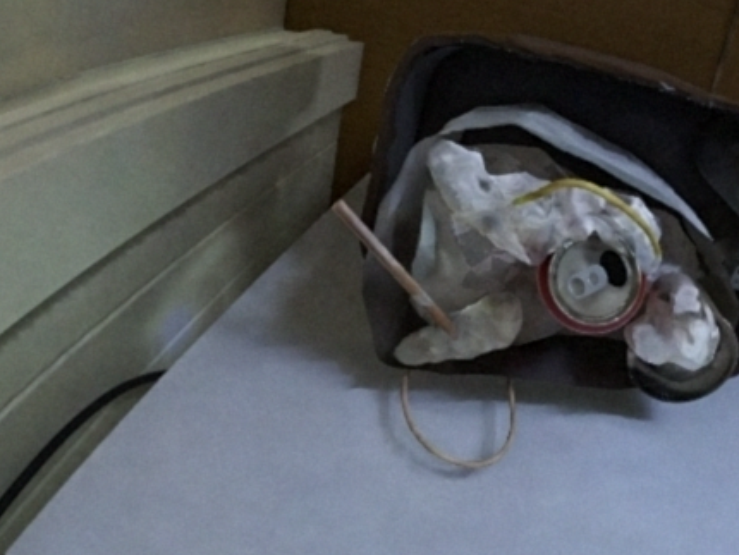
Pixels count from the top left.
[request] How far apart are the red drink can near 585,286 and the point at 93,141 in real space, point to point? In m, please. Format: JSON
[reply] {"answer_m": 0.318}
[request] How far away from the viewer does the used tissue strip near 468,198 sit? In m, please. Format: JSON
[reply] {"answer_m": 0.365}
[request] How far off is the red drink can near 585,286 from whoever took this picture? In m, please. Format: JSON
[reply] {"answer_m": 0.389}
